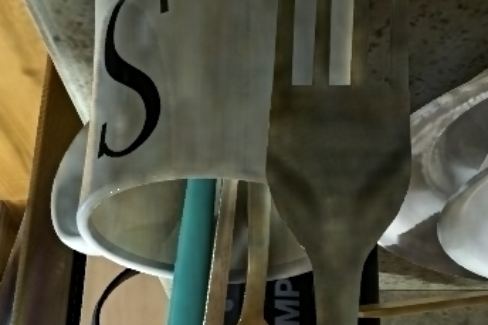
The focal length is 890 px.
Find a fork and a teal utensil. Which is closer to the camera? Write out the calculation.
Fork: pixel (351, 153), depth: about 16.0 cm
Teal utensil: pixel (203, 216), depth: about 33.1 cm
Depths: 16.0 < 33.1
Answer: fork
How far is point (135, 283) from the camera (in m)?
0.684
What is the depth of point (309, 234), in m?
0.160
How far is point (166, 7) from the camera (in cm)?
28.9
